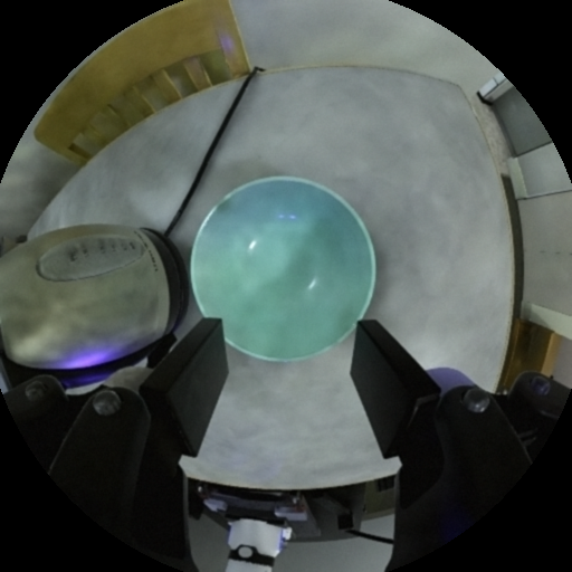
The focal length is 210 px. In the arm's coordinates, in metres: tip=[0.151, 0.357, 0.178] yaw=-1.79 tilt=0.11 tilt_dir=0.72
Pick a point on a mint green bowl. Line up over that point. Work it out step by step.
Mint green bowl: pixel (288, 305)
Going straight down, the gripper lands at: (300, 283)
Error right in the image ≈ -0.011 m
Error up in the image ≈ -0.023 m
Image right, in the arm's axes = (cos(yaw), sin(yaw)) = (cos(-1.79), sin(-1.79)) = (-0.217, -0.976)
Image up, in the arm's axes = (-sin(yaw), cos(yaw)) = (0.976, -0.217)
Move = error right × image right + error up × image up = -0.011 × (-0.217, -0.976) + (-0.023) × (0.976, -0.217) = (-0.020, 0.016) m
Goal = tip + move = (0.151, 0.357) + (-0.020, 0.016) = (0.131, 0.373) m
Length of the move = √((-0.020)² + 0.016²) = 0.026 m
Lined up to begin with (within 0.02 m)? 0.026 ≥ 0.02, so no
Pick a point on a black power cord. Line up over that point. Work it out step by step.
Black power cord: pixel (219, 133)
Going straight down, the gripper lands at: (300, 283)
Error right in the image ≈ -0.096 m
Error up in the image ≈ 0.187 m
Image right, in the arm's axes = (cos(yaw), sin(yaw)) = (cos(-1.79), sin(-1.79)) = (-0.217, -0.976)
Image up, in the arm's axes = (-sin(yaw), cos(yaw)) = (0.976, -0.217)
Move = error right × image right + error up × image up = -0.096 × (-0.217, -0.976) + 0.187 × (0.976, -0.217) = (0.203, 0.053) m
Goal = tip + move = (0.151, 0.357) + (0.203, 0.053) = (0.354, 0.410) m
Length of the move = √(0.203² + 0.053²) = 0.210 m
Lined up to begin with (within 0.02 m)? 0.210 ≥ 0.02, so no
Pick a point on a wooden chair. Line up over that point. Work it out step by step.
Wooden chair: pixel (234, 58)
Going straight down, the gripper lands at: (300, 283)
Error right in the image ≈ -0.089 m
Error up in the image ≈ 0.334 m
Image right, in the arm's axes = (cos(yaw), sin(yaw)) = (cos(-1.79), sin(-1.79)) = (-0.217, -0.976)
Image up, in the arm's axes = (-sin(yaw), cos(yaw)) = (0.976, -0.217)
Move = error right × image right + error up × image up = -0.089 × (-0.217, -0.976) + 0.334 × (0.976, -0.217) = (0.345, 0.014) m
Goal = tip + move = (0.151, 0.357) + (0.345, 0.014) = (0.496, 0.371) m
Length of the move = √(0.345² + 0.014²) = 0.345 m
Lined up to begin with (within 0.02 m)? 0.345 ≥ 0.02, so no
